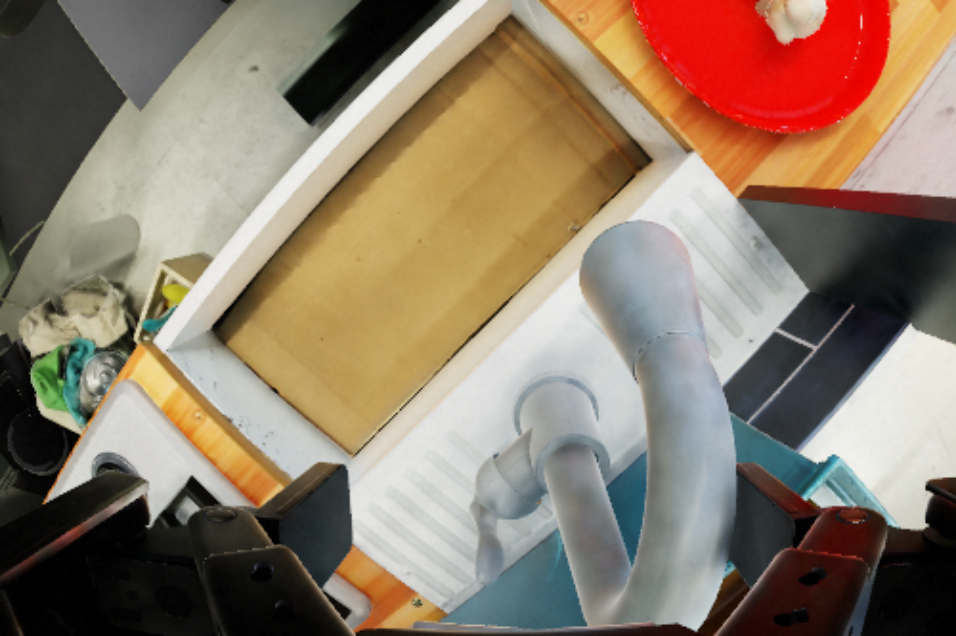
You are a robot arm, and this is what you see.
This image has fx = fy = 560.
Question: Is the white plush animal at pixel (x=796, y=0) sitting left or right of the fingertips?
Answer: right

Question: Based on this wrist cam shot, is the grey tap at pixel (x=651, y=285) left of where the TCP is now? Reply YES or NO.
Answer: NO

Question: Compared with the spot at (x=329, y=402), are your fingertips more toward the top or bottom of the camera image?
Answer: bottom

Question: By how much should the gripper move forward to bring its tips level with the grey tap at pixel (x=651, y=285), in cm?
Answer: roughly 1.7 cm

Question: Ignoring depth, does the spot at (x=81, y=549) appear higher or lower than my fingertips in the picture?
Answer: lower

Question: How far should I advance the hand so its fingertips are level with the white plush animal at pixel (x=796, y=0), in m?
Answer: roughly 0.110 m

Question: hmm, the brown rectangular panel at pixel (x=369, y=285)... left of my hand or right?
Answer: left

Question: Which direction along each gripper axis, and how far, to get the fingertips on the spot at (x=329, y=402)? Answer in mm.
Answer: left by 158 mm, down by 36 mm and forward by 270 mm

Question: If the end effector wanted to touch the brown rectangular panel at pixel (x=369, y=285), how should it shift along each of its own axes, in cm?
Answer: left by 12.1 cm, up by 5.3 cm and forward by 25.8 cm

